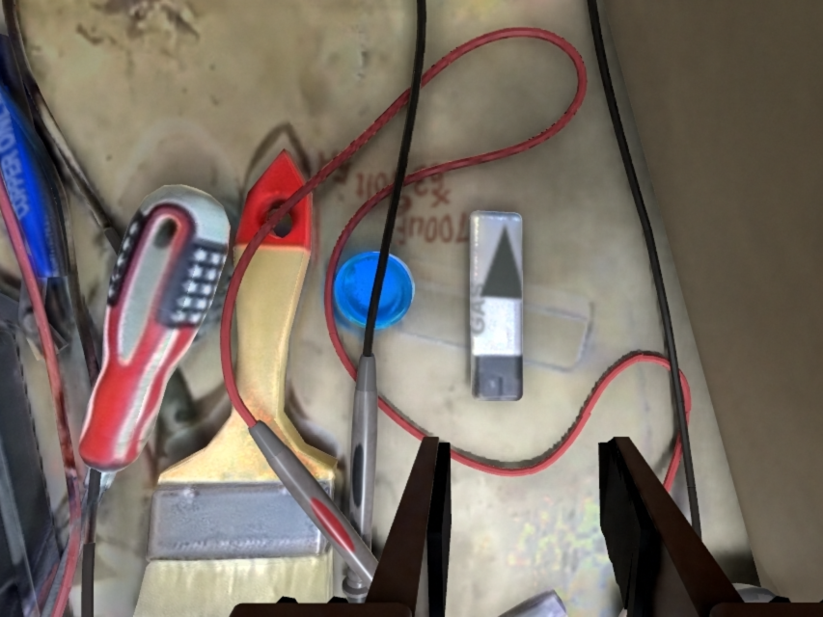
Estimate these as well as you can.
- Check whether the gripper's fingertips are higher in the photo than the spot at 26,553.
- Yes.
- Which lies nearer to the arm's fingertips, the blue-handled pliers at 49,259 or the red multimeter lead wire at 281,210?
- The red multimeter lead wire.
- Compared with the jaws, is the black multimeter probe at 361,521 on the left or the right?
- Left.
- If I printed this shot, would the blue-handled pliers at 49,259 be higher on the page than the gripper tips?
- Yes.
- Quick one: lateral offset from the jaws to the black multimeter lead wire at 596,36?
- 1.3 inches right.
